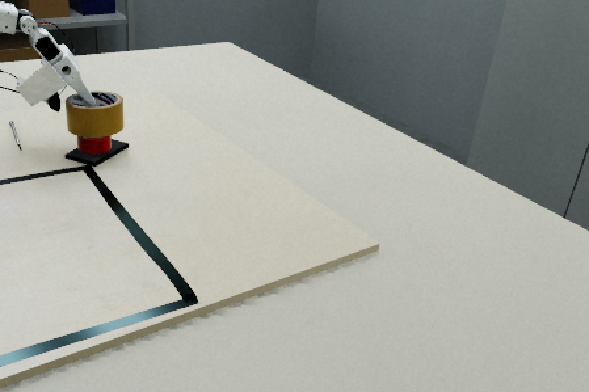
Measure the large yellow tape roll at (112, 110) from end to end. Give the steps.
Physical span ≈ 8.7 cm
Edges: (66, 114), (123, 114)
Apparent span = 123 - 66 = 57 px
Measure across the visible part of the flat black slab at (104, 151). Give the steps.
Physical span ≈ 9.9 cm
Edges: (73, 160), (128, 146)
Apparent span = sqrt((128 - 73)^2 + (160 - 146)^2) = 57 px
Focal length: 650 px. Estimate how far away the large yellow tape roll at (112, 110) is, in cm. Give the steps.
Distance from the camera = focal length * physical span / apparent span = 650 * 8.7 / 57 = 99.2 cm
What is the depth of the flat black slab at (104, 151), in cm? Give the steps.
Distance from the camera = focal length * physical span / apparent span = 650 * 9.9 / 57 = 112.9 cm
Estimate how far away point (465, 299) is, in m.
0.83
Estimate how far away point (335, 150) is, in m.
1.22
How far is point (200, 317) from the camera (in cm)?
76.0
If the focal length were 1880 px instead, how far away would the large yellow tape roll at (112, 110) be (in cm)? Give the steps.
Distance from the camera = focal length * physical span / apparent span = 1880 * 8.7 / 57 = 286.9 cm
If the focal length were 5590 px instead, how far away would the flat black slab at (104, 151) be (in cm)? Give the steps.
Distance from the camera = focal length * physical span / apparent span = 5590 * 9.9 / 57 = 970.9 cm
